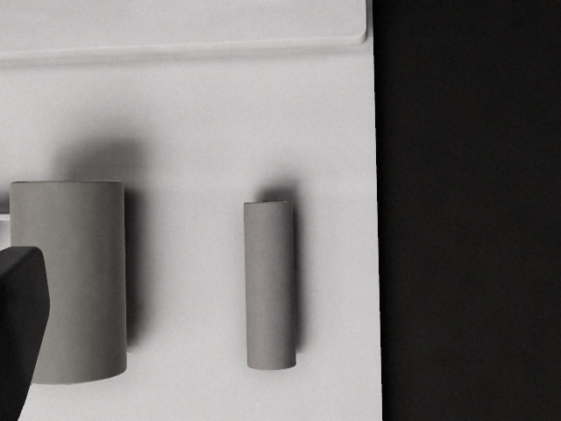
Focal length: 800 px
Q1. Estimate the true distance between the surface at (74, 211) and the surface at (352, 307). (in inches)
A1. 3.5 inches

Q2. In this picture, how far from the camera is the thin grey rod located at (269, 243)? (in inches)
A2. 9.4 inches

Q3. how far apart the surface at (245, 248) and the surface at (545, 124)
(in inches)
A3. 4.0 inches

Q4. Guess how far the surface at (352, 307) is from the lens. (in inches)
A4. 9.9 inches

